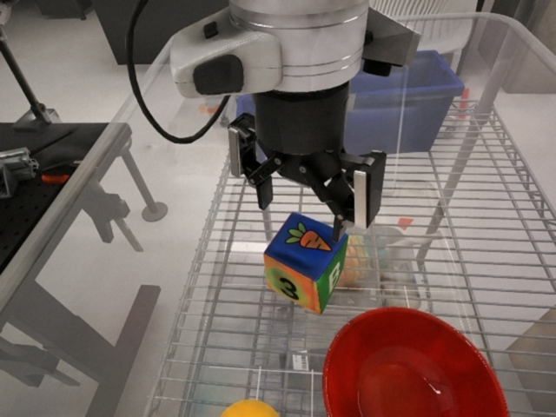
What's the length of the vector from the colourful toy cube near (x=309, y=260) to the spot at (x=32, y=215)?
0.436 metres

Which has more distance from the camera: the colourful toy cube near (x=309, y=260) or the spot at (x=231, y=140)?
the colourful toy cube near (x=309, y=260)

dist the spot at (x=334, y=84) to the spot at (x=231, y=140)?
0.130 metres

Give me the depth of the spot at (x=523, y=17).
0.561 metres

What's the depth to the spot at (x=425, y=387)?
0.354 metres

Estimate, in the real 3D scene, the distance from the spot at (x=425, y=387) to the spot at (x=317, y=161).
0.266 metres

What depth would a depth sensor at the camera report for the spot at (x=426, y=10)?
1.280 metres

